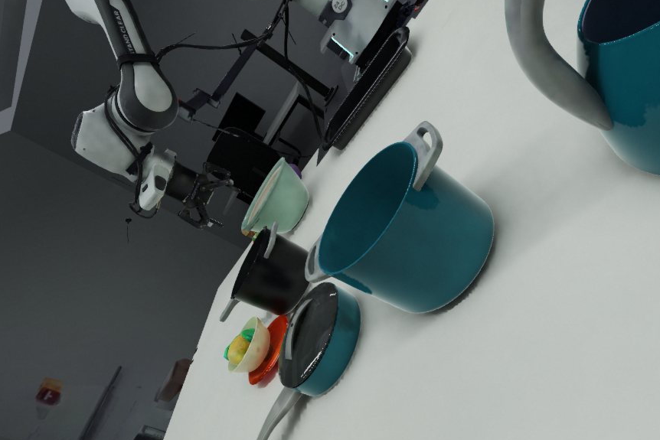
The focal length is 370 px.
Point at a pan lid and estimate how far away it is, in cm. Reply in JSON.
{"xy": [309, 336], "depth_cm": 35.0}
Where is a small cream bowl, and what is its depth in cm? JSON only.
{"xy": [259, 346], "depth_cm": 49.1}
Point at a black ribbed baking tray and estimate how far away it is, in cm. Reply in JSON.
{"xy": [396, 63], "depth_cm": 61.6}
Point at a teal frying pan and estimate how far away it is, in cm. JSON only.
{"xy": [345, 314], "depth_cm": 34.7}
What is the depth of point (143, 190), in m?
0.74
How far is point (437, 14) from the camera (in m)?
0.62
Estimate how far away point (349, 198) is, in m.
0.33
